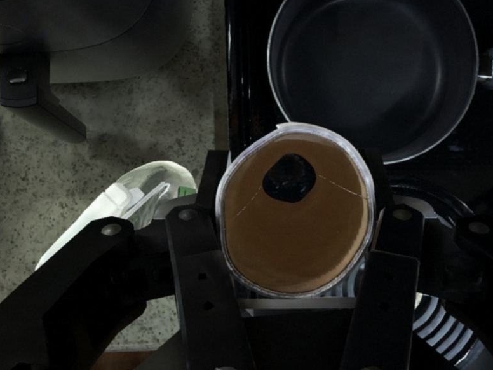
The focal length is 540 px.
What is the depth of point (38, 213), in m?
0.624
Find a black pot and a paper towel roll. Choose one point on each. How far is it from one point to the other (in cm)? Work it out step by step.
Black pot: at (391, 33), depth ≈ 56.9 cm
Paper towel roll: at (261, 226), depth ≈ 25.4 cm
Gap in the image plane ≈ 19.6 cm
Depth gap = 56.9 - 25.4 = 31.5 cm
Straight-line distance = √(gap in the image plane² + depth gap²) = √(19.6² + 31.5²) = 37.1 cm
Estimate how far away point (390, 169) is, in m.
0.579
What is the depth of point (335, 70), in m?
0.567
